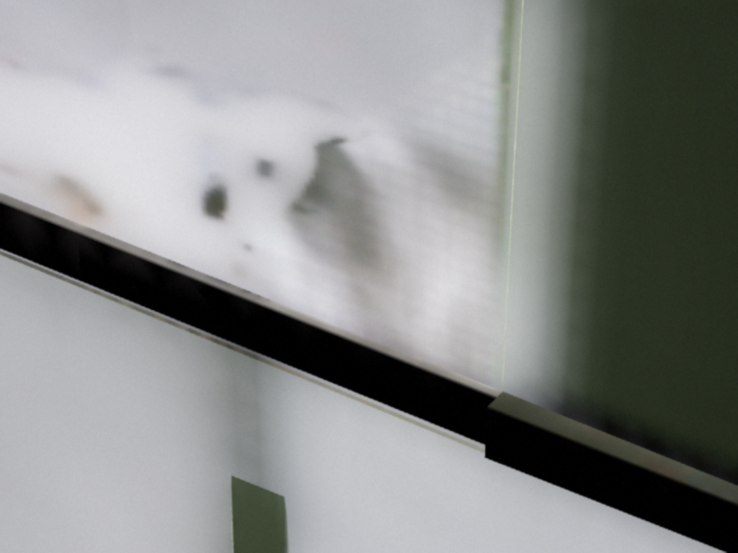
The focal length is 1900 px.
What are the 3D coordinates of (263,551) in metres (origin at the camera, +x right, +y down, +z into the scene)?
(-0.101, 0.263, 1.817)

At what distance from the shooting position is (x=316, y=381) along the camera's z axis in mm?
1659

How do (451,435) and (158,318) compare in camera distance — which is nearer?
(451,435)

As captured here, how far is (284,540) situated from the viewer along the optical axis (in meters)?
1.791

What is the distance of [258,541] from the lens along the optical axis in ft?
5.953

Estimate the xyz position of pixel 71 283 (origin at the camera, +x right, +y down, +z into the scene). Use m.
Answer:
(-0.280, 0.007, 1.792)

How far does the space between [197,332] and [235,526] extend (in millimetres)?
217

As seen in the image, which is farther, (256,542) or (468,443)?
(256,542)

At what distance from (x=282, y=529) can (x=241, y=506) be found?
0.158 ft

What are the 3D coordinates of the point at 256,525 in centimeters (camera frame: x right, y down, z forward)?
(-10.7, 23.7, 180.6)

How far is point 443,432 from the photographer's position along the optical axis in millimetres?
1597

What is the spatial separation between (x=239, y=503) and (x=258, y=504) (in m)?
0.024

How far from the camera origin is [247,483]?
178.6 cm

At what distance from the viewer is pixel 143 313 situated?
1.749 meters

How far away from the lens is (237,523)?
1821 millimetres

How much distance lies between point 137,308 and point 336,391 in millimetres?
226

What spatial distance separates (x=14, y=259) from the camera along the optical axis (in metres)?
1.828

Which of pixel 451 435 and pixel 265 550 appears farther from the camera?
pixel 265 550

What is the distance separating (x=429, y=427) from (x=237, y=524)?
30.2 cm

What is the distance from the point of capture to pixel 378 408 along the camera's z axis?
5.334 feet

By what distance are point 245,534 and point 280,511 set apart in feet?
0.209
